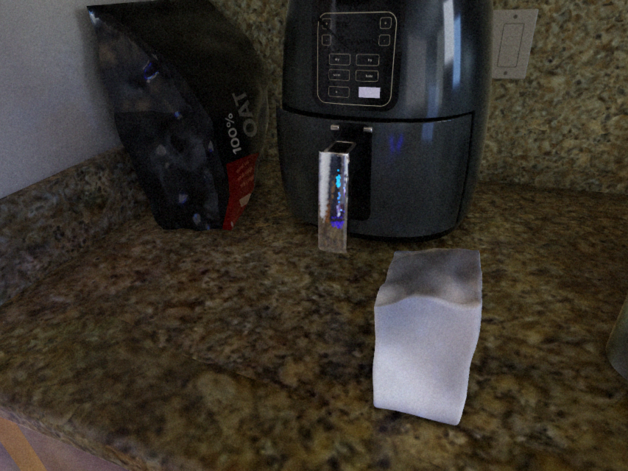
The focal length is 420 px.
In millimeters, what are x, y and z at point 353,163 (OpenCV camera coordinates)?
(43, -77, 457)

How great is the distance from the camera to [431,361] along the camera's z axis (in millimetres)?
308

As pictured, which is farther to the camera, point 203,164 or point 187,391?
point 203,164

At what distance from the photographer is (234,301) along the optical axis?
1.586ft

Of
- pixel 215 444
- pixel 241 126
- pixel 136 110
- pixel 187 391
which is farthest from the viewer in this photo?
pixel 241 126

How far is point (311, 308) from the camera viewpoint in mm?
466

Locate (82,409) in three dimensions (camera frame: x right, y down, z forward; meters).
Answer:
(-0.200, 0.151, 0.368)

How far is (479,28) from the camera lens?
1.485 ft

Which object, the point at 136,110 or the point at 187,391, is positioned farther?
the point at 136,110

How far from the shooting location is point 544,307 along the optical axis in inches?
17.70

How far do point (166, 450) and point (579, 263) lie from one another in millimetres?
493

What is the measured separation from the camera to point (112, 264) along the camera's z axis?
560 millimetres

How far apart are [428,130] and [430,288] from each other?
235 mm

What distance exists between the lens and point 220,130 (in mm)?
571

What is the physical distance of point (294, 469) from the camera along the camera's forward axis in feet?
1.028

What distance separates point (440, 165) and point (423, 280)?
0.226 metres

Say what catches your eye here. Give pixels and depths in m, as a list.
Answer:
- white small box [430, 331]: 0.294 m
- air fryer [380, 194]: 0.513 m

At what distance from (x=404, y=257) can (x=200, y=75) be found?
1.302 feet
